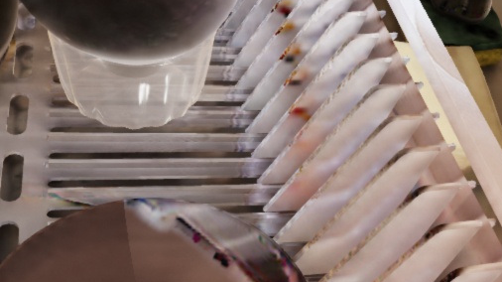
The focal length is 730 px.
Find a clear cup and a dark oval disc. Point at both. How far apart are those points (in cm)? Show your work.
Clear cup: at (99, 95), depth ≈ 33.0 cm
Dark oval disc: at (457, 0), depth ≈ 46.4 cm
Offset in the image plane ≈ 20.9 cm
Depth offset = 46.4 − 33.0 = 13.4 cm
Total distance = √(offset in the image plane² + depth offset²) = √(20.9² + 13.4²) = 24.8 cm
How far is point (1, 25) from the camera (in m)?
0.33
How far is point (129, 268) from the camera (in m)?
0.29
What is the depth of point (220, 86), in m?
0.38
